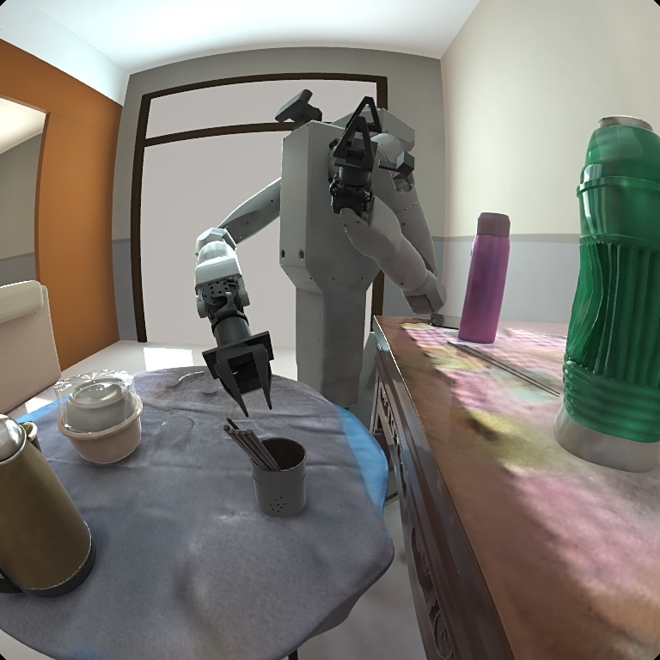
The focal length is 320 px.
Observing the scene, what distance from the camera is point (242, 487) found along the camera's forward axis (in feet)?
1.55

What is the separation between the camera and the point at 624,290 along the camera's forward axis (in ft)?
0.63

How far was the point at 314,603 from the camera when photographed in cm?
27.4

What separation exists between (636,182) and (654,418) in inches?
8.32

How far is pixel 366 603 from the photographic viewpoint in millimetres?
702

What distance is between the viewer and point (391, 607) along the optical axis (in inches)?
26.94

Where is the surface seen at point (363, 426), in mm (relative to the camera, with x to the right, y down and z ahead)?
(73, 214, 682)

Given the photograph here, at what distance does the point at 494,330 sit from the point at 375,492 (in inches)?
15.47

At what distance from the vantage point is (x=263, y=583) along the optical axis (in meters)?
0.30

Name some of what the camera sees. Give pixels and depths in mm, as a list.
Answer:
- pink thermos bottle [491, 296]: 569 mm
- grey utensil holder [271, 492]: 399 mm
- round container [104, 400]: 436 mm

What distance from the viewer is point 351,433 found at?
0.65 m

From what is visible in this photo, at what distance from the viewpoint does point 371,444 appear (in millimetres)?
613

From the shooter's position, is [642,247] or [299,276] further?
[299,276]

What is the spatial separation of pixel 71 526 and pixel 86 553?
4.7 cm

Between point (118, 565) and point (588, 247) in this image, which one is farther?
point (118, 565)

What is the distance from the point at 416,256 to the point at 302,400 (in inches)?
18.20

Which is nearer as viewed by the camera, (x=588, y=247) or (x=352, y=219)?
(x=588, y=247)

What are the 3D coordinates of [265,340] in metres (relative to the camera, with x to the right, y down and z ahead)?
(-0.095, 0.016, 0.461)
